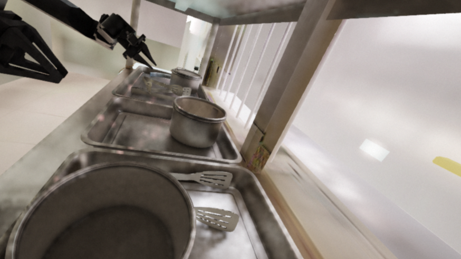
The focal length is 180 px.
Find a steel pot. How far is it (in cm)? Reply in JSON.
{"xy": [201, 133], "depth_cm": 51.9}
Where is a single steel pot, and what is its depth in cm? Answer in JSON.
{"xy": [93, 248], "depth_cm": 24.4}
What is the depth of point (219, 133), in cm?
62.9
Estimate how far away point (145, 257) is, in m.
0.251
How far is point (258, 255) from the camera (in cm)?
30.2
